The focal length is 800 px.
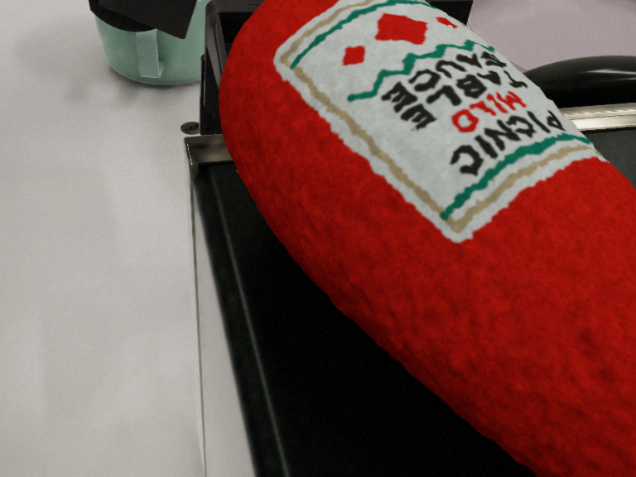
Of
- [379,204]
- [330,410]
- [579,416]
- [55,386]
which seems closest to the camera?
[579,416]

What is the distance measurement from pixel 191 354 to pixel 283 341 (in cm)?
27.5

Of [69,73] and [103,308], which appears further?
[69,73]

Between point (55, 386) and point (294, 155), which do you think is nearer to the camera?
point (294, 155)

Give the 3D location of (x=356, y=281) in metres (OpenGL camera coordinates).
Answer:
(0.009, -0.010, -0.188)

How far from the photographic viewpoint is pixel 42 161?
2.023 ft

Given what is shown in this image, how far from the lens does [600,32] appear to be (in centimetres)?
84.9

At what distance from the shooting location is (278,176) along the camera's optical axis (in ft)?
0.662

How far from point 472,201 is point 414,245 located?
1.6 cm

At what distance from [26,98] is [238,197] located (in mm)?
483

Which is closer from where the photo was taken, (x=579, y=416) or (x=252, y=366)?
(x=579, y=416)

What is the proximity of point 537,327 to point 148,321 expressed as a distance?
371 mm

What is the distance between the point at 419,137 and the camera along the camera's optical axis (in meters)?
0.179

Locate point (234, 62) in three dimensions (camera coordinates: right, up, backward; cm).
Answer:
(-2.2, 4.8, -21.7)

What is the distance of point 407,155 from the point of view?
17.9cm

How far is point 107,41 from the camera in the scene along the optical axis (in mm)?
695

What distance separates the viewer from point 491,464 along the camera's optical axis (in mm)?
192

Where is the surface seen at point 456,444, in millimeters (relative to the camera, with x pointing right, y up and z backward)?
(34, -51, -196)

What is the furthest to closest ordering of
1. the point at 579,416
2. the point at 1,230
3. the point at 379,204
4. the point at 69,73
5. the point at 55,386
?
the point at 69,73
the point at 1,230
the point at 55,386
the point at 379,204
the point at 579,416

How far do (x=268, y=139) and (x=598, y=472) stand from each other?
4.27 inches

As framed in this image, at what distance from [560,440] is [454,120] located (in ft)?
0.238

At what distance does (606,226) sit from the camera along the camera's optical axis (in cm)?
16.5

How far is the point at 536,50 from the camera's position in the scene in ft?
2.650
